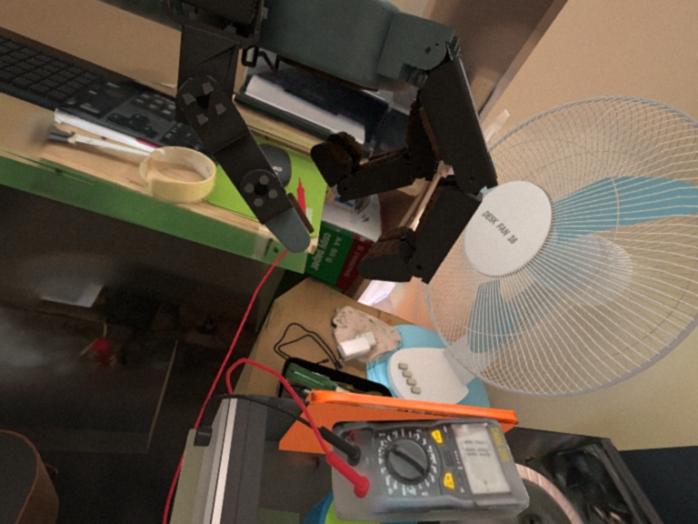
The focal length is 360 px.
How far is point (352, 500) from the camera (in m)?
0.242
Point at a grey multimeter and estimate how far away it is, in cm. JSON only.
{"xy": [457, 465], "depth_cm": 26.4}
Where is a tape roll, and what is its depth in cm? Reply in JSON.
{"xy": [176, 190], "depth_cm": 41.7}
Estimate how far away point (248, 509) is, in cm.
20.5
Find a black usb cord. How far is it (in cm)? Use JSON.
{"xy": [338, 364], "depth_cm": 65.9}
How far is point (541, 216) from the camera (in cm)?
43.4
